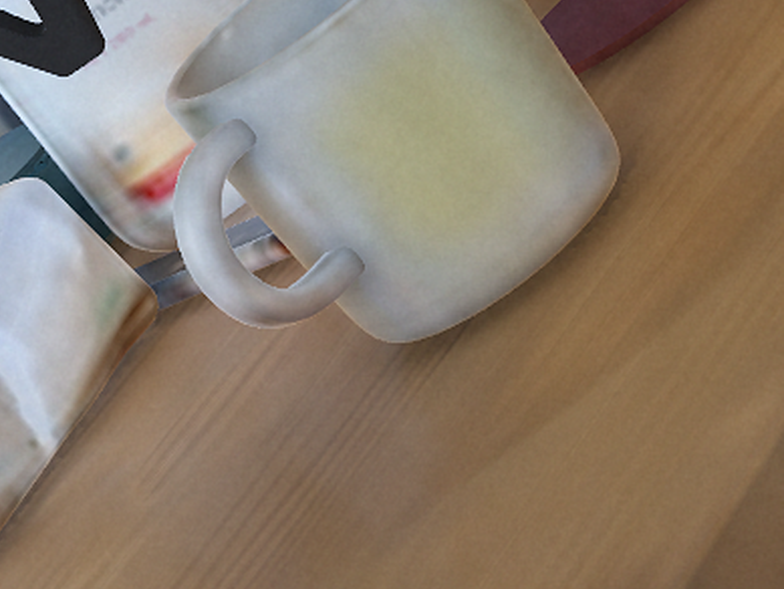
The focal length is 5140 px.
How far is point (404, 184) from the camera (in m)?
1.229
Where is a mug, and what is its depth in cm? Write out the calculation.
Pixel: (355, 122)
Opposite edges: (189, 270), (544, 28)
Size in the image = √((544 - 189)² + (270 - 28)²) = 430 px
Real size ≈ 10.8 cm
Distance from the camera = focal length × real size / size in the image = 5140 × 10.8 / 430 = 129.1 cm
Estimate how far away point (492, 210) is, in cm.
123.2
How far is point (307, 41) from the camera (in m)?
1.219
